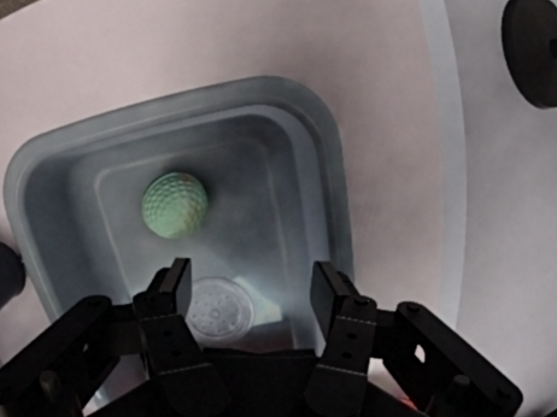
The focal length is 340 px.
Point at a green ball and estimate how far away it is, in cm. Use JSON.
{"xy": [176, 199], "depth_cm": 18.8}
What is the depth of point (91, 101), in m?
0.15
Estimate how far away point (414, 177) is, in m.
0.16
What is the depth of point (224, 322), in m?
0.26
